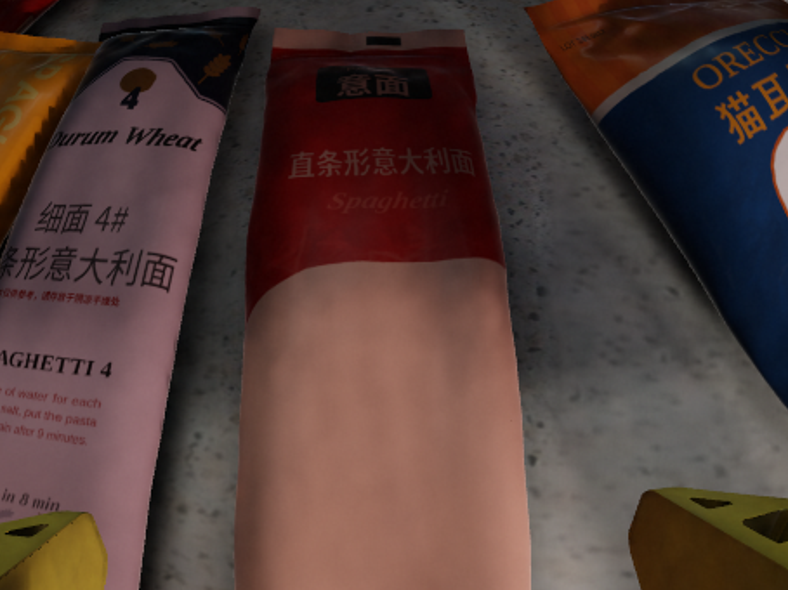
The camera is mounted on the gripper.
(1) How distant is pixel (61, 458) from the gripper fingertips?
A. 0.188 meters
B. 0.365 meters
C. 0.097 meters
Solution: C
(2) How far in the gripper's pointing direction does the red pink pasta bag at pixel (412, 323) lie beyond the fingertips?
A. 0.155 meters
B. 0.106 meters
C. 0.073 meters
Solution: C
(3) In order to align with the red pink pasta bag at pixel (412, 323), should the arm translate left or right?
A. right
B. left
Solution: A
